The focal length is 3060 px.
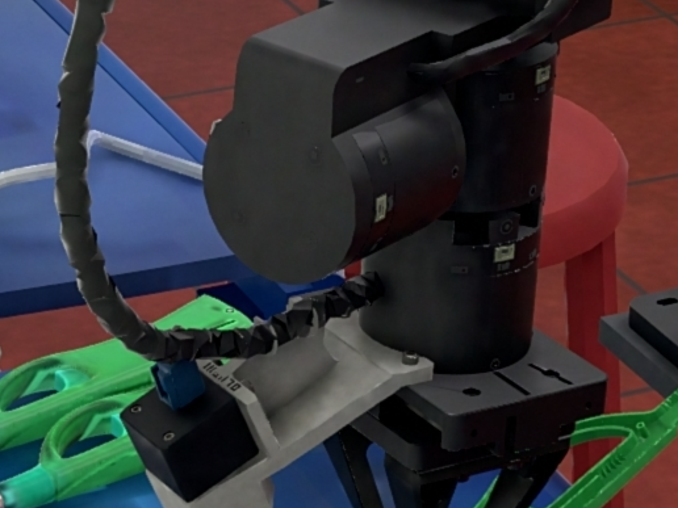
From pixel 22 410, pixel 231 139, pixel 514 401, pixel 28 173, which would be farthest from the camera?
pixel 28 173

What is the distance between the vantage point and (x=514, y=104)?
95.1 cm

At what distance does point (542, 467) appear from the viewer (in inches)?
40.17

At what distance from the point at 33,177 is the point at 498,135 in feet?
1.64

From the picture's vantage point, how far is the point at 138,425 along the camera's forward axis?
95.7 cm

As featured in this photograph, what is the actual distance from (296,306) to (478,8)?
0.365ft

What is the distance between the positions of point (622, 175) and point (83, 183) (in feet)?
4.56

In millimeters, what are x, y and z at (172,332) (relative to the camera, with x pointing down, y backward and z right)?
(24, -938, -51)

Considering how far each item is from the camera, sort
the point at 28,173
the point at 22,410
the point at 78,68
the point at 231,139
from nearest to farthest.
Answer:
1. the point at 78,68
2. the point at 231,139
3. the point at 22,410
4. the point at 28,173

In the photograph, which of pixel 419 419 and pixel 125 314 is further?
pixel 419 419

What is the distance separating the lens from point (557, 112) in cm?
230.6

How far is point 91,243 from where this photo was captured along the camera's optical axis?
88.3cm

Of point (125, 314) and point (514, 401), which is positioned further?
point (514, 401)

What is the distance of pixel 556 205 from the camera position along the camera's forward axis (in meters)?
2.16

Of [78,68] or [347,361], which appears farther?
[347,361]

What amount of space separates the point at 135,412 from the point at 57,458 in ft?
0.81

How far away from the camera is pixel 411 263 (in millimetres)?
972

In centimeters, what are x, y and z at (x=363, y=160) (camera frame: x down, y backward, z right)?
(-2.7, -89.1, 0.7)

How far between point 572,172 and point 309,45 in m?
1.32

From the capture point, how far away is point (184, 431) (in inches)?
37.28

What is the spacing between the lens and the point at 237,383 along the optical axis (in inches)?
37.68

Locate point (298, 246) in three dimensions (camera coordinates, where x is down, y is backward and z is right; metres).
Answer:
(-0.002, -0.904, -0.012)
